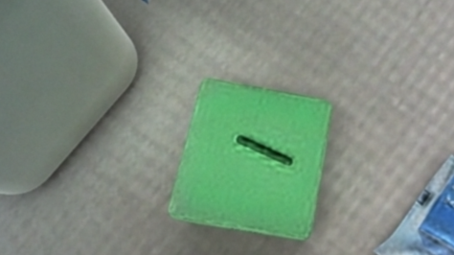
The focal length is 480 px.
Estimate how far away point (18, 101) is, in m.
0.239
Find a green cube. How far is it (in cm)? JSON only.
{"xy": [250, 151], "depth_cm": 24.8}
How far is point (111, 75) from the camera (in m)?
0.296
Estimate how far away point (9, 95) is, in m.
0.230
